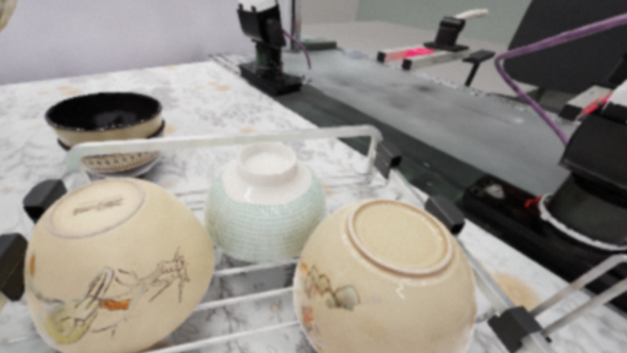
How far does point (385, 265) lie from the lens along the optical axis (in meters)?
0.138

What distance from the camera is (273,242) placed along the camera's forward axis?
198 mm

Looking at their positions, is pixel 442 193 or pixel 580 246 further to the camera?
pixel 442 193

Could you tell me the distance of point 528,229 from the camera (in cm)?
30.2

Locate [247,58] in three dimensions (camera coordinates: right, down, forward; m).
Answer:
(-0.214, -0.376, 0.852)

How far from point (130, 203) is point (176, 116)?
382mm

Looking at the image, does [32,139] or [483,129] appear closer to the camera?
[32,139]

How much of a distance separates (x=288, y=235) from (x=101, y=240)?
0.113 metres

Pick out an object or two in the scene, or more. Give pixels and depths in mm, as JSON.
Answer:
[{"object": "cream bowl", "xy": [107, 245], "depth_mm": 134}, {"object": "tan bowl", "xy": [396, 311], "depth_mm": 133}, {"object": "pale green bowl", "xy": [250, 201], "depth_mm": 196}, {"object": "silver wire dish rack", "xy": [45, 193], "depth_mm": 185}]

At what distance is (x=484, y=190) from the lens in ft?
1.152

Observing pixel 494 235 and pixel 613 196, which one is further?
pixel 494 235

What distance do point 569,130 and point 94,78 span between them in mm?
1035

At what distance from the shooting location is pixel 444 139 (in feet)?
1.662

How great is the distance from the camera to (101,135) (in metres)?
0.265

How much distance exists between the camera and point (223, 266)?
0.817 feet

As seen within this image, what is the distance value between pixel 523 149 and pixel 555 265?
0.271 meters

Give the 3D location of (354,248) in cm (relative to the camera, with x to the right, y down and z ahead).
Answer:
(2.1, 3.8, 14.8)

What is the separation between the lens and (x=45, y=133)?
1.315ft
